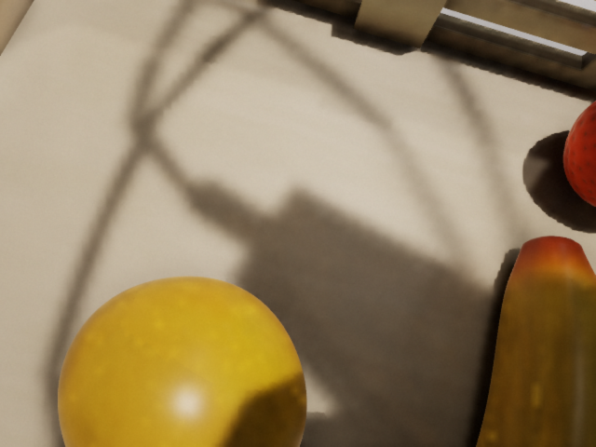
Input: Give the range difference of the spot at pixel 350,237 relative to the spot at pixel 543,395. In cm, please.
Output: 3.5
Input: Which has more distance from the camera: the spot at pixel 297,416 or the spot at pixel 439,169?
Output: spot at pixel 439,169
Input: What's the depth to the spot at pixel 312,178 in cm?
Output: 15.0
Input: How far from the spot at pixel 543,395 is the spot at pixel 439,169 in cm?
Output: 8.5
